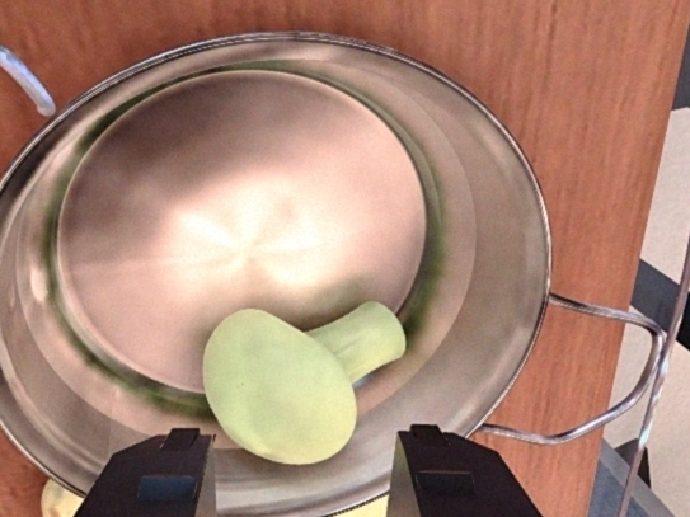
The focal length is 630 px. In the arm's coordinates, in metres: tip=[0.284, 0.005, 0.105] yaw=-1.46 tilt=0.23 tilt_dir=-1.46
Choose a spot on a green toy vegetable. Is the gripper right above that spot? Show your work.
Green toy vegetable: at (248, 390)
Going straight down, the gripper lands at: (260, 343)
Gap right in the picture ≈ -0.003 m
Gap up in the picture ≈ -0.008 m
Picture right, in the arm's axes = (cos(yaw), sin(yaw)) = (cos(-1.46), sin(-1.46)) = (0.111, -0.994)
Picture up, in the arm's axes = (-sin(yaw), cos(yaw)) = (0.994, 0.111)
Move = gap right · picture right + gap up · picture up = -0.003 · (0.111, -0.994) + (-0.008) · (0.994, 0.111) = (-0.008, 0.002) m
Goal = tip + move = (0.284, 0.005) + (-0.008, 0.002) = (0.276, 0.007) m
Length of the move = √((-0.008)² + 0.002²) = 0.008 m
Lined up (within 0.02 m)? 0.008 < 0.02, so yes
